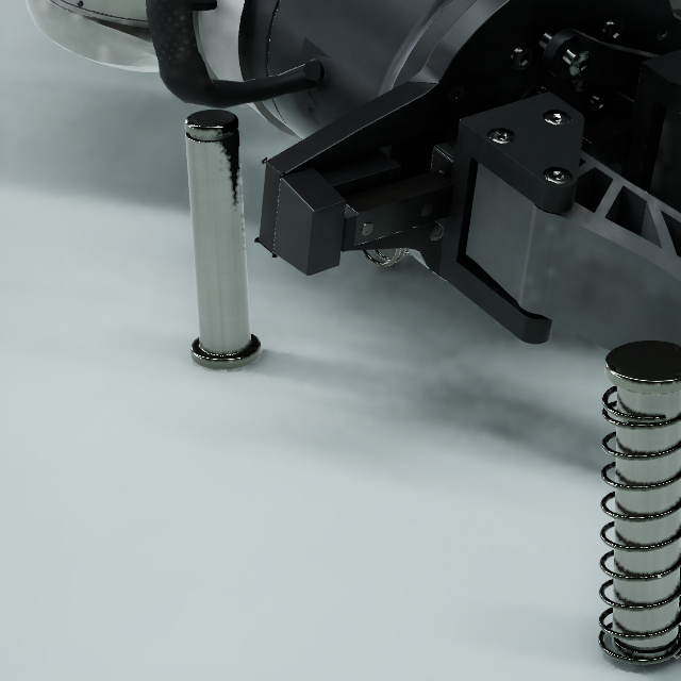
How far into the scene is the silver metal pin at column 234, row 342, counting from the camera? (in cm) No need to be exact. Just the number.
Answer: 54
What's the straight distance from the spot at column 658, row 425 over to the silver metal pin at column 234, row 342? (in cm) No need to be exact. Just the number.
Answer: 16
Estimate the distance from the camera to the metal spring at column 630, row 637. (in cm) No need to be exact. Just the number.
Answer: 43
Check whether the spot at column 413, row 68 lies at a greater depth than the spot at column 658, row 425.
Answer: yes
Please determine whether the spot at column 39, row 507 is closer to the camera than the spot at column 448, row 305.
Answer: yes
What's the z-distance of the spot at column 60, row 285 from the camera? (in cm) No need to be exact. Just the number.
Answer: 59
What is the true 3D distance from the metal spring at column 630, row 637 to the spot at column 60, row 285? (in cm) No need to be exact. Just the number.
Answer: 21
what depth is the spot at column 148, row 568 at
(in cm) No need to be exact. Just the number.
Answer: 47
